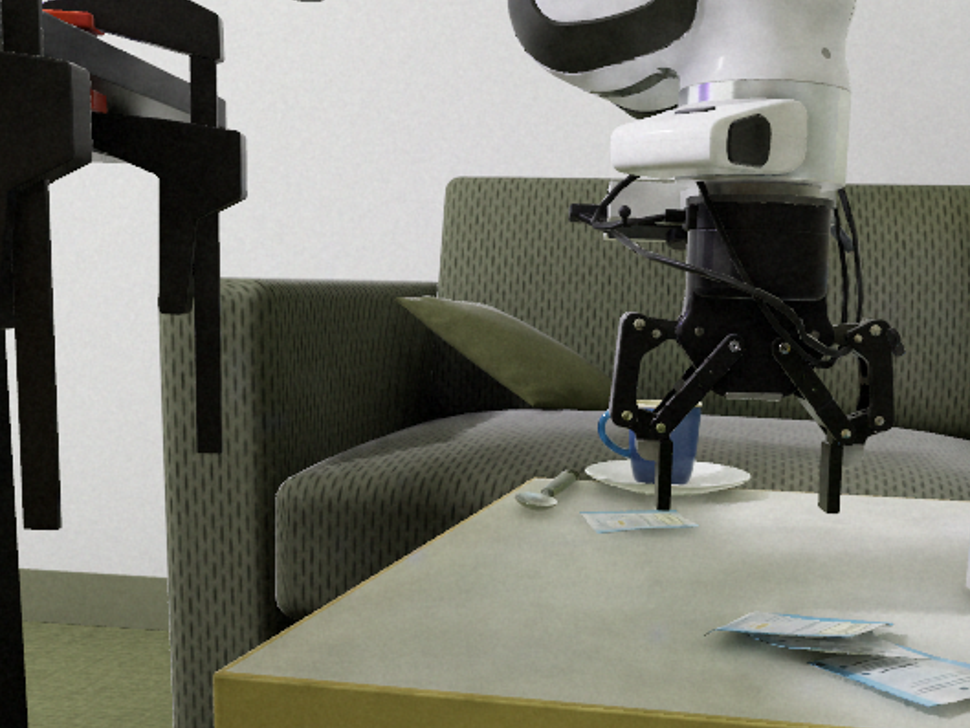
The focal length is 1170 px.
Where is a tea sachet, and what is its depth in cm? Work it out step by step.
Pixel: (783, 628)
Opposite edges: (730, 623), (889, 623)
Size in the image = 889 - 730 = 159 px
Physical size: about 8.3 cm
Depth = focal length * physical size / size in the image = 1170 * 8.3 / 159 = 61.1 cm
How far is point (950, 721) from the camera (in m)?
0.481
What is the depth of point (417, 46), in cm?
189.5
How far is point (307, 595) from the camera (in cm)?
118.0
